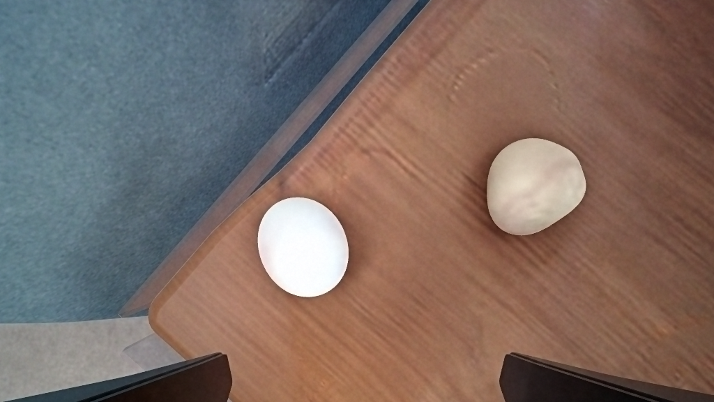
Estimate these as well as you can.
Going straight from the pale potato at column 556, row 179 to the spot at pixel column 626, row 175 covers 6.5 cm.
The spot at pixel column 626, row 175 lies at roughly 23.5 cm from the camera.
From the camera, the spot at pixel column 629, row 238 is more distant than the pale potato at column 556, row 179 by 3.2 cm.
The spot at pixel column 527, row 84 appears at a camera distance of 23.9 cm.
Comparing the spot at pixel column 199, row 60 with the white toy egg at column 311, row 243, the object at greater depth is the spot at pixel column 199, row 60.
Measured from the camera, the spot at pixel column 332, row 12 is 29.7 cm away.
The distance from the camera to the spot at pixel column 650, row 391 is 6.3 cm.
